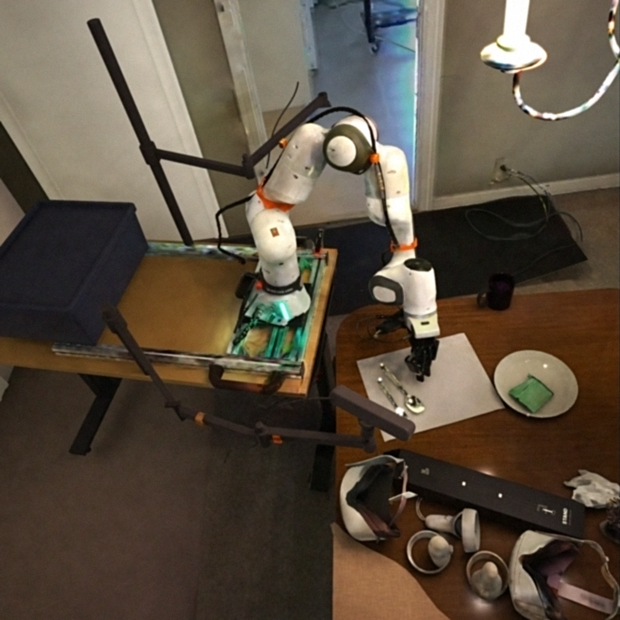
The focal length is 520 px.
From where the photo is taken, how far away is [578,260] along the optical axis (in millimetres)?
2816

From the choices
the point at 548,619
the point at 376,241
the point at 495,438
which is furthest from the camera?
the point at 376,241

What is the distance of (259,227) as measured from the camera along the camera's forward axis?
138.0 centimetres

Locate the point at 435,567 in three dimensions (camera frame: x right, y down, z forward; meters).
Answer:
(0.294, 0.605, 1.229)

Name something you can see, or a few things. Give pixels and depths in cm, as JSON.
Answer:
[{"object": "openwork ornament", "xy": [608, 527], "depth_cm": 121.0}, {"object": "white vr headset", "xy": [356, 491], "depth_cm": 126.4}, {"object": "white vr controller", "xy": [471, 531], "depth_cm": 118.3}, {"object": "black mug", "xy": [503, 295], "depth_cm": 162.1}]

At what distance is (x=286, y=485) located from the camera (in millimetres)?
2225

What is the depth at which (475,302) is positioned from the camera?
1.71 metres

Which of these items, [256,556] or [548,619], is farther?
[256,556]

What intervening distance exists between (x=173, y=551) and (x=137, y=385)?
0.88 meters

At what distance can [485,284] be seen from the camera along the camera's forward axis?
2.79 metres

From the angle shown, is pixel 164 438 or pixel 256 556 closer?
pixel 256 556

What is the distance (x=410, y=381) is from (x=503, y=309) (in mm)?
400

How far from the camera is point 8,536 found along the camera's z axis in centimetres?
224.3

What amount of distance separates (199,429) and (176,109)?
5.266 feet

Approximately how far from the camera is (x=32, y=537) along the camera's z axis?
7.309ft

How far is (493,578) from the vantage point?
1.10 meters

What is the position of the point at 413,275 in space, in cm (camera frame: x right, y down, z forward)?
(26.1, -8.6, 132.2)

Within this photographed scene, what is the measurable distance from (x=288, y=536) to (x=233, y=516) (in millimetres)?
249
